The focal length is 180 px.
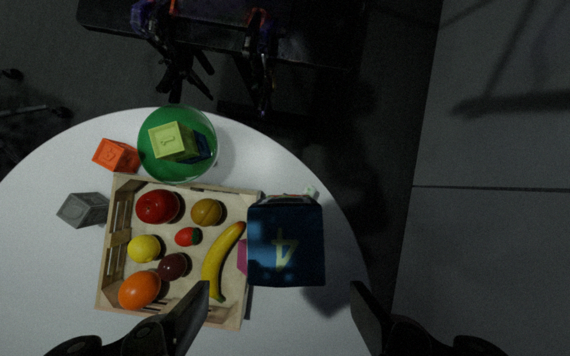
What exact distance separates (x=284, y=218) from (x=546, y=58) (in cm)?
102.9

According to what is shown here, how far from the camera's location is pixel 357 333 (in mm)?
408

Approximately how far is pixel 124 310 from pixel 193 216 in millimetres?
239

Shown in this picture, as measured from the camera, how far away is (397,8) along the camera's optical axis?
114.4 cm

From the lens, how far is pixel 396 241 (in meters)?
1.13

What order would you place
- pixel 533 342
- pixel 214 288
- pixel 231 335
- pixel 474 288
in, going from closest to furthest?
pixel 214 288 < pixel 231 335 < pixel 533 342 < pixel 474 288

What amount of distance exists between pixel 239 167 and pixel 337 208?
245 millimetres

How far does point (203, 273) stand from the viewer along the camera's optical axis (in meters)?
0.38

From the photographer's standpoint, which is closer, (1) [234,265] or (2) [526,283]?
(1) [234,265]

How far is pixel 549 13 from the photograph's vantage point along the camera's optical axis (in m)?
0.60

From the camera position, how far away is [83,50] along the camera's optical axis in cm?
120.4

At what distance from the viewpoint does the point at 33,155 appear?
0.43 metres

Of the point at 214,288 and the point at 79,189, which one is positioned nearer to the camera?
the point at 214,288

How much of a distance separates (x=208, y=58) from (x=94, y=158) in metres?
1.09

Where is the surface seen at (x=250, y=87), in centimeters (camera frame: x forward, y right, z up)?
(69.8, -13.3, 34.8)

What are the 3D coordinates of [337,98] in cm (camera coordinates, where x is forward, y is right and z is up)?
(114.9, 33.4, 50.3)

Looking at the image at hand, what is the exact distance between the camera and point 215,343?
41.5 centimetres
